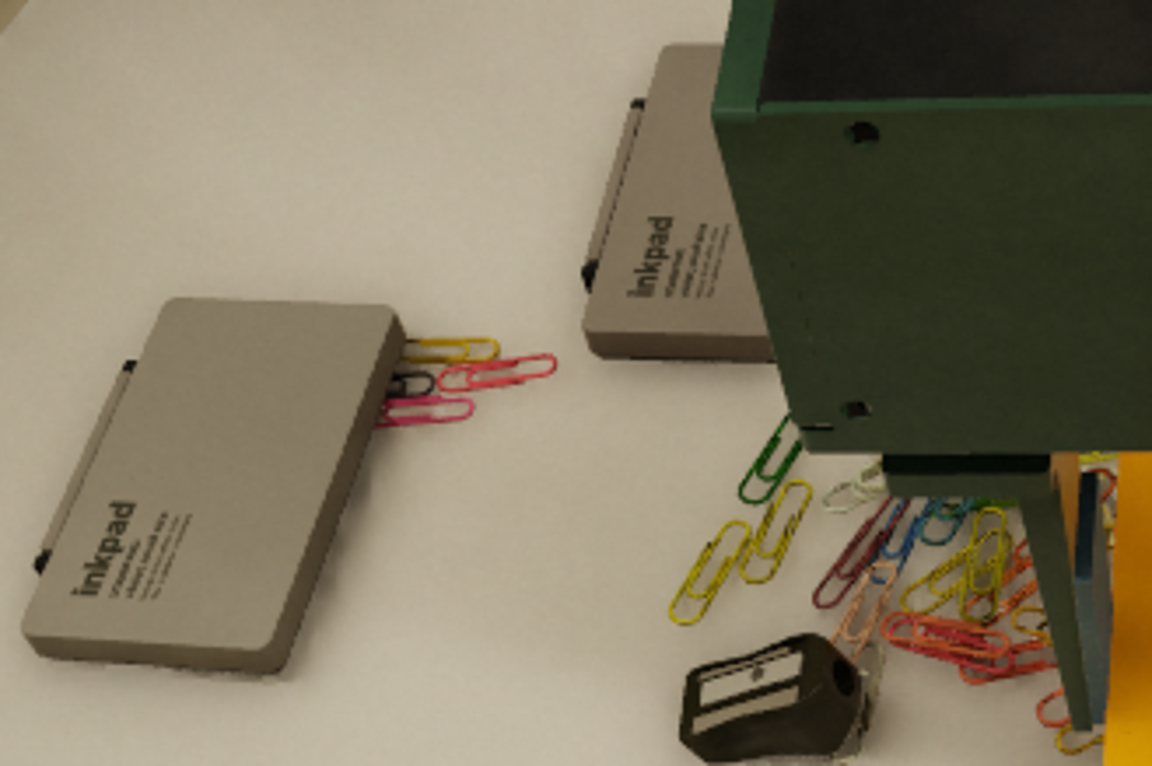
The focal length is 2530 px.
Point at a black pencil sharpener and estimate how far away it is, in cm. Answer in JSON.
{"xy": [803, 715], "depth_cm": 49.7}
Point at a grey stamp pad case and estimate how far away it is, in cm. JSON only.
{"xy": [152, 536], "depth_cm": 55.1}
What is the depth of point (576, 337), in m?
0.591
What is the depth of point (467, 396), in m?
0.583
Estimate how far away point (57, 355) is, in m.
0.607
